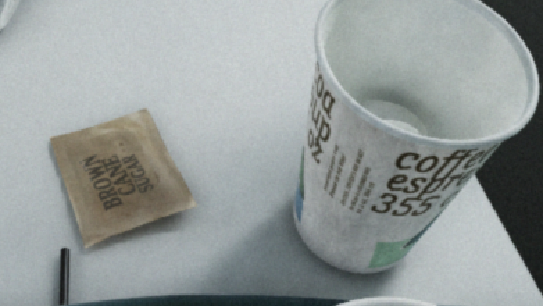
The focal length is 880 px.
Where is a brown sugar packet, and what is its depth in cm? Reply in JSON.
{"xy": [124, 159], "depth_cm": 41.2}
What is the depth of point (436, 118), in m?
0.40
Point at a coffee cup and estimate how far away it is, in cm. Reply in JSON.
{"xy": [363, 24], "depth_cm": 37.5}
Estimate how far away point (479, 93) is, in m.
0.37
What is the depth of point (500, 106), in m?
0.36
